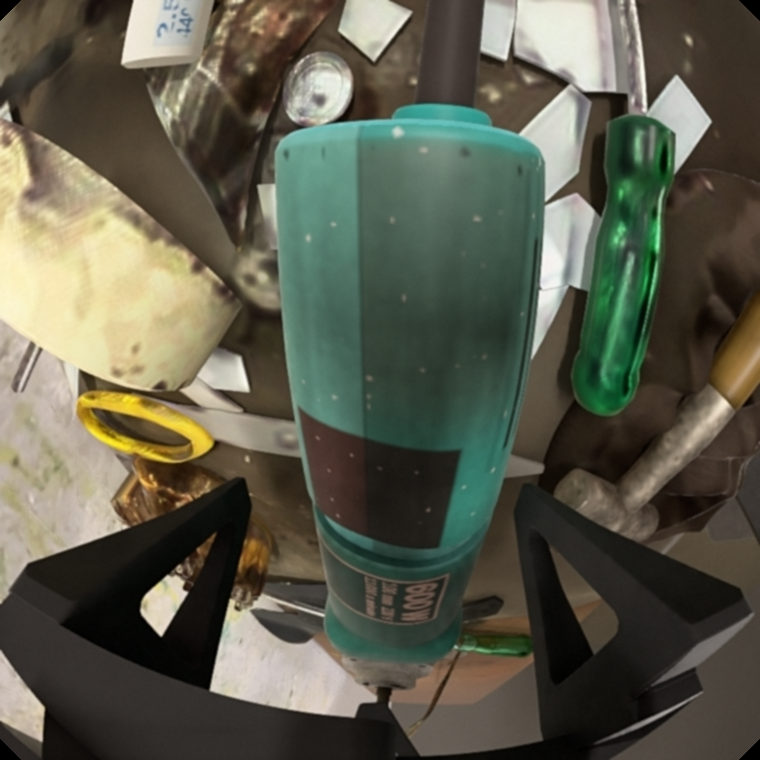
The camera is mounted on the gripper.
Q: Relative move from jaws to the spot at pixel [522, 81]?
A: Right 4.2 cm, up 13.1 cm, forward 2.7 cm.
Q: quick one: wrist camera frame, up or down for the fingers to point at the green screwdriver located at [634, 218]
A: Up.
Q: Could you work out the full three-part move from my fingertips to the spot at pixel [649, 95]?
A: Right 8.9 cm, up 13.8 cm, forward 2.2 cm.
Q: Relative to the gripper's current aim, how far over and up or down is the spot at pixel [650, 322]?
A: Right 8.6 cm, up 5.9 cm.
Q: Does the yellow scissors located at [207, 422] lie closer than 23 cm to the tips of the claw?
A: Yes.
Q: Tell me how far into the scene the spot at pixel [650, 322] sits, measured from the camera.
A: Approximately 9.2 cm.
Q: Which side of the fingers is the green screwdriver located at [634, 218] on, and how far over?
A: Right 7.2 cm.
